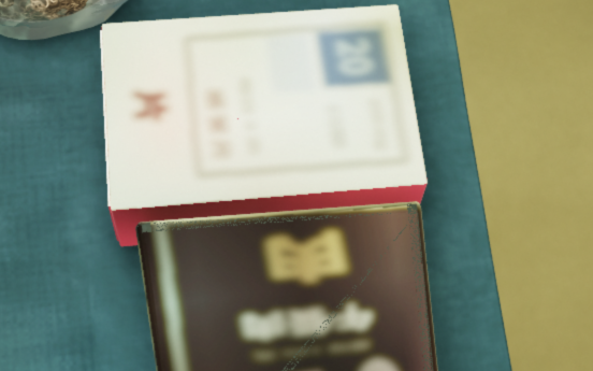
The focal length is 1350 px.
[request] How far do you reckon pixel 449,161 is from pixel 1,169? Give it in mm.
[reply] Approximately 161 millimetres.
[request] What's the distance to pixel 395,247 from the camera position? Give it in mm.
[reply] I'd say 430 millimetres.
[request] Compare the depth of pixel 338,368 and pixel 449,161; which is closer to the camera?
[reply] Should be pixel 338,368.
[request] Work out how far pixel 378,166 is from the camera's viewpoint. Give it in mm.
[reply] The depth is 449 millimetres.
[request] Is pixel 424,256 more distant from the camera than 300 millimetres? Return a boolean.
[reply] true
